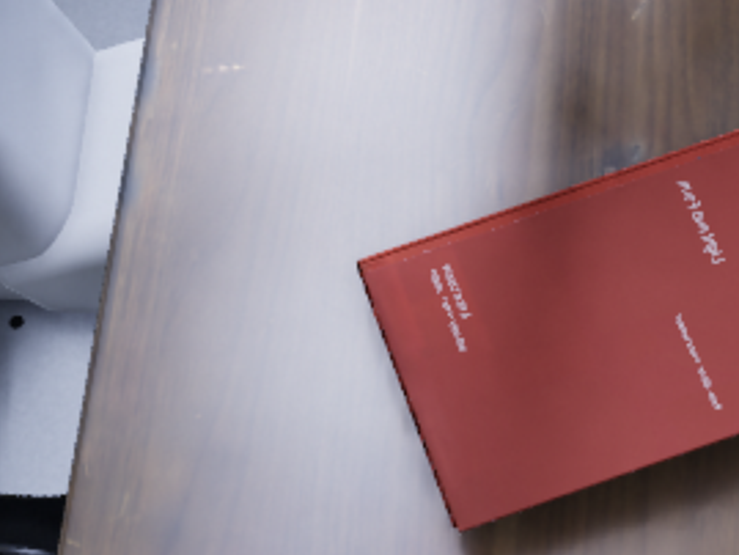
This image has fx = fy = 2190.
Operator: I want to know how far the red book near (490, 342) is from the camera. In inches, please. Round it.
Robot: 44 in
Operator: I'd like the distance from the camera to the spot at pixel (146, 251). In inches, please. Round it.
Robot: 47 in
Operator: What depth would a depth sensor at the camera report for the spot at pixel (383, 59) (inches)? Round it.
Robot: 48 in
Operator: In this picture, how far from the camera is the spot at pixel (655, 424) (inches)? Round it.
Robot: 43 in
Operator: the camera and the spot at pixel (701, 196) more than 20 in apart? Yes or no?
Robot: Yes
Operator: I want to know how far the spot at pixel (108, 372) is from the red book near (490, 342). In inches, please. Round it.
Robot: 8 in
